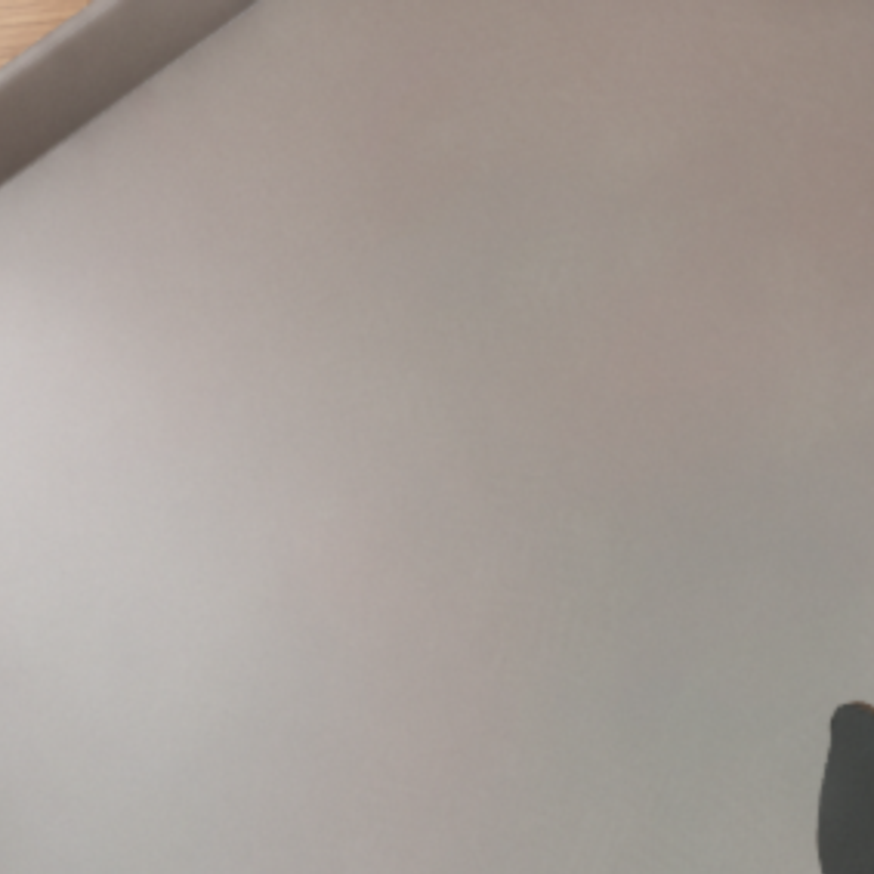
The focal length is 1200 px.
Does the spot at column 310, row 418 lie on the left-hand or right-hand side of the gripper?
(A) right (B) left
B

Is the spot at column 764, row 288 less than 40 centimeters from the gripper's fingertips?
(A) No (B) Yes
B

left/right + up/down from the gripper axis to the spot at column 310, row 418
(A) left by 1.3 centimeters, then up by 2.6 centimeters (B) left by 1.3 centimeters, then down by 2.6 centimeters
B

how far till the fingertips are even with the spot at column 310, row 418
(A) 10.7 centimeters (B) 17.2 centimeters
B

